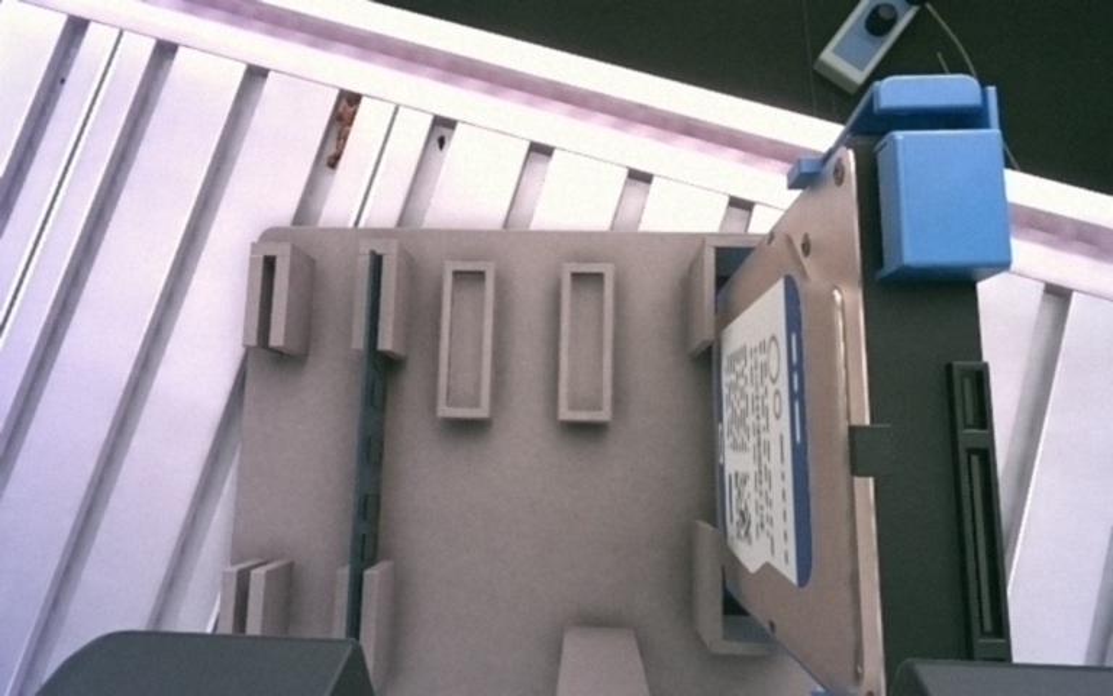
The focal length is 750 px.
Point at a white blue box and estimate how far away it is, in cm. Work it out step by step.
Position in the image: (855, 36)
Opposite edges: (848, 17), (889, 49)
Apparent span = √((889 − 848)² + (49 − 17)²) = 52 px
Real span ≈ 7.6 cm
Depth = focal length × real span ÷ apparent span = 750 × 7.6 ÷ 52 = 109.6 cm
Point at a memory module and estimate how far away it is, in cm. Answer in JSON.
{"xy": [374, 408], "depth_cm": 26.0}
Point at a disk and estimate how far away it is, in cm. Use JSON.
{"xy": [820, 387], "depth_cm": 14.2}
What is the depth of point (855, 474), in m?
0.121
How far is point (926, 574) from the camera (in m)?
0.119
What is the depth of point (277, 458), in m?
0.275
